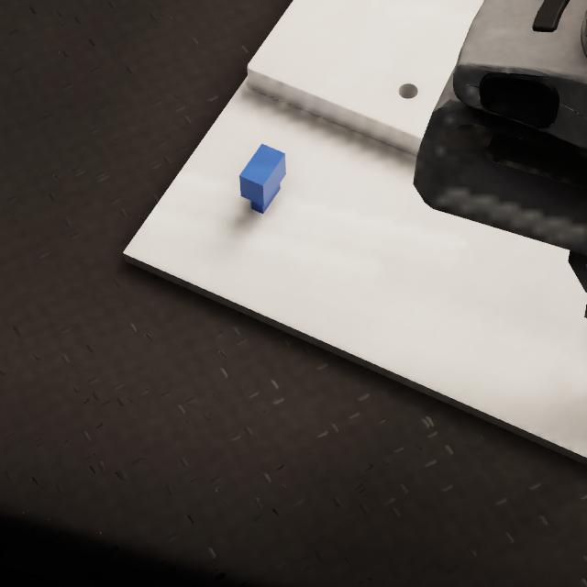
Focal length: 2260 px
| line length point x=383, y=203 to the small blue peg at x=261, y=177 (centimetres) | 6 |
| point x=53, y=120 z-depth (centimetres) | 108 |
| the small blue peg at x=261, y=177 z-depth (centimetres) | 102 |
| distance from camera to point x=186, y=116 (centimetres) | 108 |
